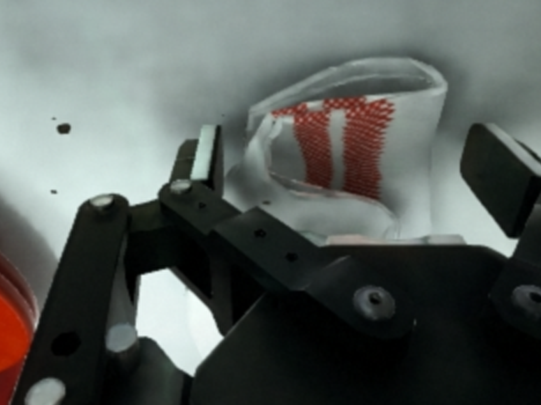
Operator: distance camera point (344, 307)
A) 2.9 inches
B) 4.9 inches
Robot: A) 2.9 inches
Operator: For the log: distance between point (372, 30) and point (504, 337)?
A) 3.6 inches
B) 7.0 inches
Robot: A) 3.6 inches
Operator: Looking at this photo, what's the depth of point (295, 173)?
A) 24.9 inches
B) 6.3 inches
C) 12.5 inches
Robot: B) 6.3 inches
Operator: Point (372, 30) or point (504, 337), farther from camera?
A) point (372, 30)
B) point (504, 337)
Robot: A) point (372, 30)
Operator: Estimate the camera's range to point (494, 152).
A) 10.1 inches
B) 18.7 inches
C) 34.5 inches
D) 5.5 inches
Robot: D) 5.5 inches
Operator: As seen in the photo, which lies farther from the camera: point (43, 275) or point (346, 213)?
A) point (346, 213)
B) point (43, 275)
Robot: B) point (43, 275)
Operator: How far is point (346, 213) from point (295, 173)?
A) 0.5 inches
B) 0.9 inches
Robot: B) 0.9 inches
